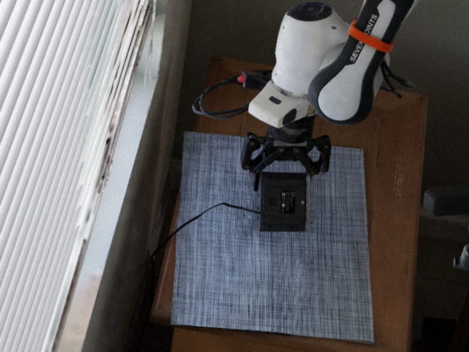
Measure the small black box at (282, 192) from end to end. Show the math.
Actual size ≈ 9.8 cm
Endpoints: (281, 231), (283, 172)
Size in pixels = sqrt((283 - 281)^2 + (231 - 172)^2) = 59 px
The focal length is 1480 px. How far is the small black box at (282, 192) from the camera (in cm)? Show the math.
Distance = focal length * actual size / size in pixels = 1480 * 9.8 / 59 = 245.8 cm
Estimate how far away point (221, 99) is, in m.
2.758
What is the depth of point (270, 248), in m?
2.520
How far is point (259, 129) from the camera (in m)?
2.719
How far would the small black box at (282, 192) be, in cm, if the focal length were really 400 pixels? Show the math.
Distance = focal length * actual size / size in pixels = 400 * 9.8 / 59 = 66.4 cm
